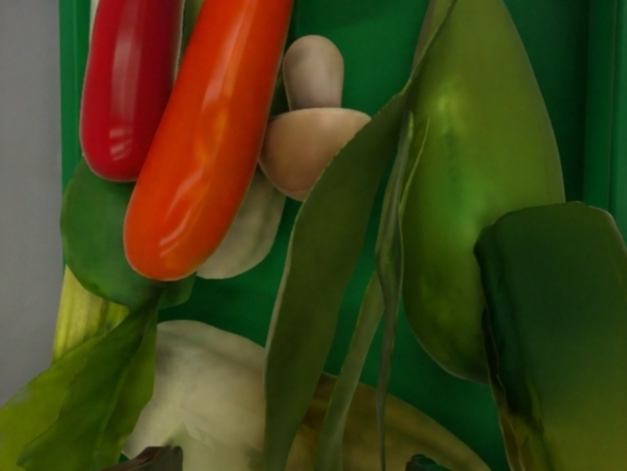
the orange vegetable at (184, 196) to the green vegetable at (561, 357) depth separation: 5 cm
the orange vegetable at (184, 196) / the green vegetable at (561, 357) distance: 12 cm
distance from camera to point (49, 210): 33 cm
